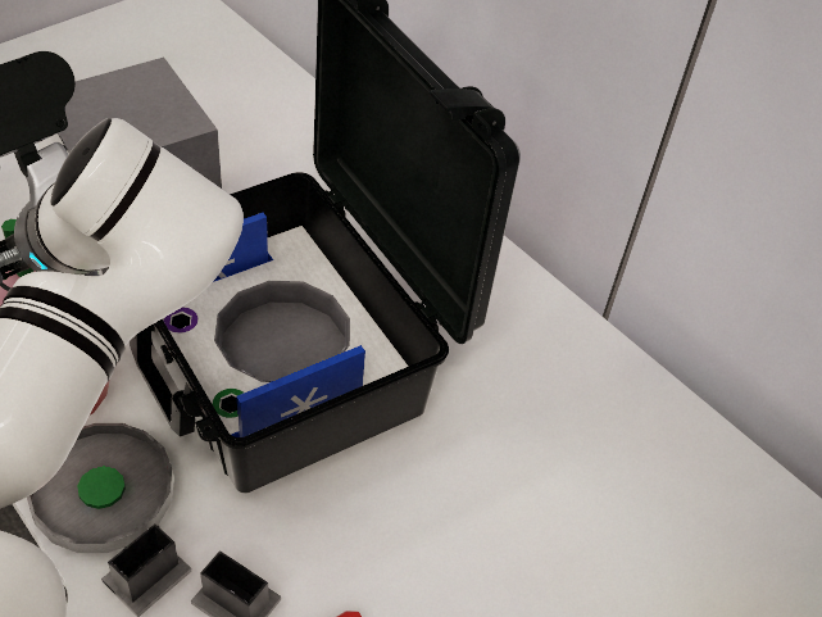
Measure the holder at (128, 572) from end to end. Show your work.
True span ≈ 6.6 cm
Edges: (115, 596), (175, 544)
Apparent span = √((175 − 115)² + (596 − 544)²) = 79 px
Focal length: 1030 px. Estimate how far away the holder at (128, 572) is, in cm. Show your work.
Depth = focal length × true span ÷ apparent span = 1030 × 6.6 ÷ 79 = 86.1 cm
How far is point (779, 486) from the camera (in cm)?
93.7
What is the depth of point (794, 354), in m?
0.90
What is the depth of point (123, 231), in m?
0.49
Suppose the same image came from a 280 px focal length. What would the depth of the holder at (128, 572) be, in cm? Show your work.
Depth = focal length × true span ÷ apparent span = 280 × 6.6 ÷ 79 = 23.4 cm
